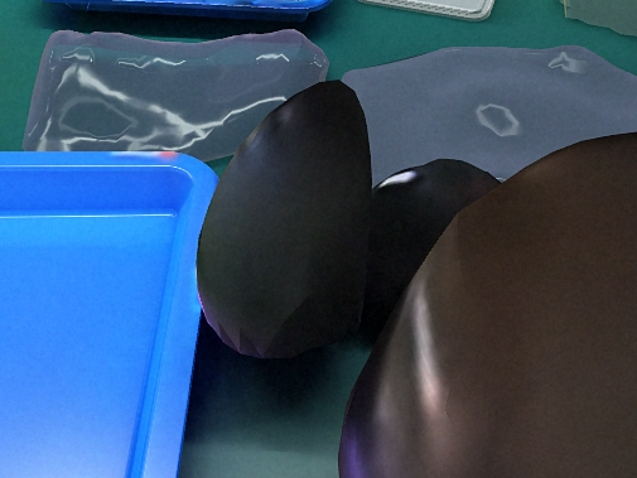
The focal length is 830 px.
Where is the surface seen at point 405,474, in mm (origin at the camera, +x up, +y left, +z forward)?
(-78, -29, 276)

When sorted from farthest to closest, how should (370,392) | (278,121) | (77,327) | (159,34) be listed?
(159,34), (77,327), (278,121), (370,392)

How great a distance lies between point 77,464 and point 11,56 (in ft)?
1.31

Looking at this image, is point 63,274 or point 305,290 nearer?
point 305,290

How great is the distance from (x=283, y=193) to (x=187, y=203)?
167mm

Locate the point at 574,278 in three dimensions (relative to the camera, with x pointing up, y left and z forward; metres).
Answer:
(-0.012, -0.078, 0.249)

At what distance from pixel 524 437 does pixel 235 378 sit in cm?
24.8

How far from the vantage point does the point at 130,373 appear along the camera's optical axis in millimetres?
466

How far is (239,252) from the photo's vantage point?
1.276 ft

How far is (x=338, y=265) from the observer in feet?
1.28

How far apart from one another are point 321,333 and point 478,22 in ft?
1.36

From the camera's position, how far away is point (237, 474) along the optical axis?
1.388 ft

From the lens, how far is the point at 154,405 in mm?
417

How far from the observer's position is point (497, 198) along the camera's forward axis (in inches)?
11.00

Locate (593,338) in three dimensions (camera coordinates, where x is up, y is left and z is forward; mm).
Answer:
(-29, -81, 241)

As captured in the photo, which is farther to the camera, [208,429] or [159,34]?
[159,34]

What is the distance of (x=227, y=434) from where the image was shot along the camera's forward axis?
0.44 meters

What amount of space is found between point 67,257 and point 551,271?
0.36m

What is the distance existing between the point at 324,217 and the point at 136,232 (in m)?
0.20

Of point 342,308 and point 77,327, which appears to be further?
point 77,327

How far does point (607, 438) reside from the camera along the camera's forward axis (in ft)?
0.77

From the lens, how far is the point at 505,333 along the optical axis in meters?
0.25

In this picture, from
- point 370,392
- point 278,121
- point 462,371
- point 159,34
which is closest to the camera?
point 462,371
